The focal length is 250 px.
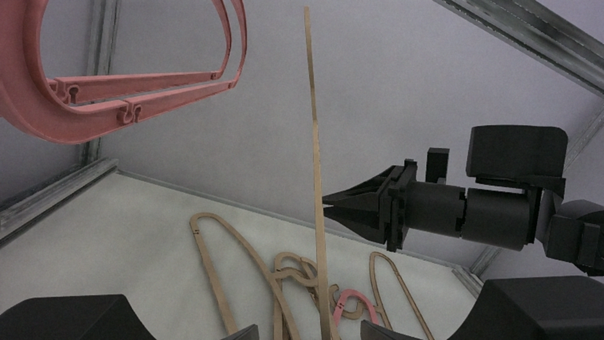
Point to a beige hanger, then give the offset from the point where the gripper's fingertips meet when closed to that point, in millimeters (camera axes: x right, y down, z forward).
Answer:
(319, 205), offset (7, -66, 17)

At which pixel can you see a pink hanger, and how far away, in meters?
(336, 316), 0.445 meters

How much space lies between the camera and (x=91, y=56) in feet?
1.624

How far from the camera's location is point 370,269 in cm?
62.7

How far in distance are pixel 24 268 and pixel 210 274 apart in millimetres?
235

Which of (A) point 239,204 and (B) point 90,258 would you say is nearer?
(B) point 90,258

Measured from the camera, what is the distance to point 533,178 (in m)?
0.218

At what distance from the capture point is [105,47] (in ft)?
1.616

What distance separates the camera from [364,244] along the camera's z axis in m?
0.743

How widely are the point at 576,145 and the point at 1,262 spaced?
1.267 metres

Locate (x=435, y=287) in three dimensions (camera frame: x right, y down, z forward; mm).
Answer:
(365, 322, 679)

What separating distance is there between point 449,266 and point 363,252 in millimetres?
369

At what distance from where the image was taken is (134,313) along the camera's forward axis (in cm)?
4.7

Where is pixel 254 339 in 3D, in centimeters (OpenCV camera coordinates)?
(-2.4, 8.7, 12.8)

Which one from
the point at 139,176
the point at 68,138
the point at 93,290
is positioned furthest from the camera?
the point at 139,176

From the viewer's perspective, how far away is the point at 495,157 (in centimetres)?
23.3

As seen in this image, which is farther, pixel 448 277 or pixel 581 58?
pixel 448 277

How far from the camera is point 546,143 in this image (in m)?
0.219

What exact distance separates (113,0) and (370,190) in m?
0.582
